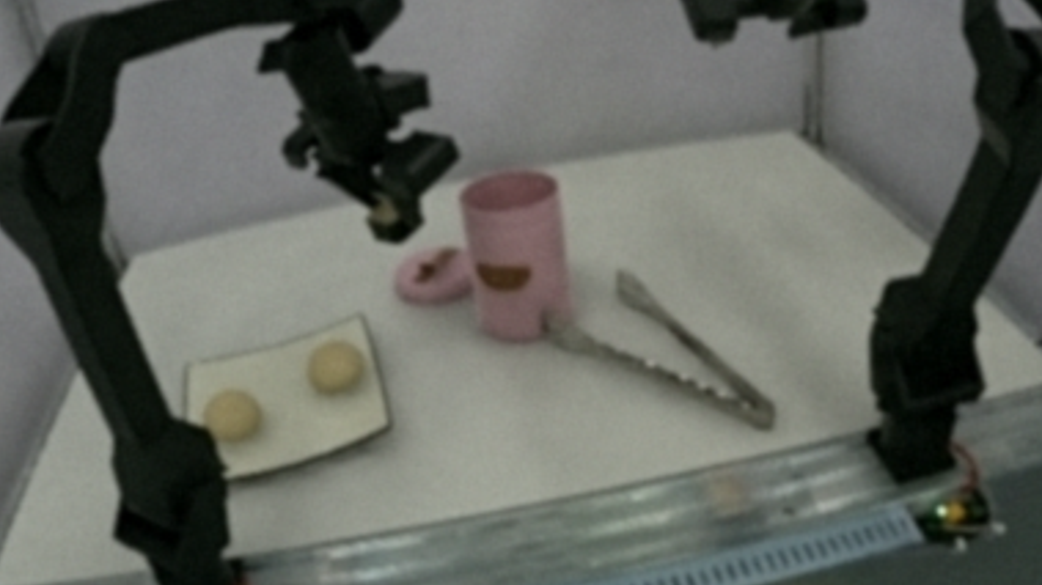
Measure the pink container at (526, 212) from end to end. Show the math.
Actual size ≈ 18.8 cm
Edges: (505, 170), (530, 342)
Size in pixels = sqrt((530 - 505)^2 + (342 - 170)^2) = 174 px
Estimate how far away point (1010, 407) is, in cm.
66.6
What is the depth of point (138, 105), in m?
1.14
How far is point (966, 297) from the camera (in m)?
0.51
